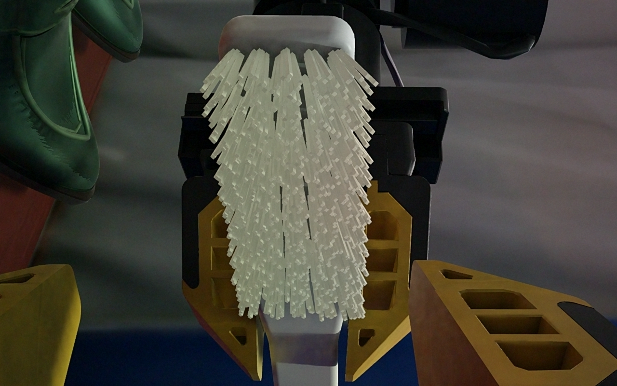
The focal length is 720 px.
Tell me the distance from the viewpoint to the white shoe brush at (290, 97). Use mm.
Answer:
149
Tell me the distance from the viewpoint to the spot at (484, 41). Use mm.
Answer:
316
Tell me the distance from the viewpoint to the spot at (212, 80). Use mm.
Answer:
152
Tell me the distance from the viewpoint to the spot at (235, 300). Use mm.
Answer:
262
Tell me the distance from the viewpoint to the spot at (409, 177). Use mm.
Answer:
244
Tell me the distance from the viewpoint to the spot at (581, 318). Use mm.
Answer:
117
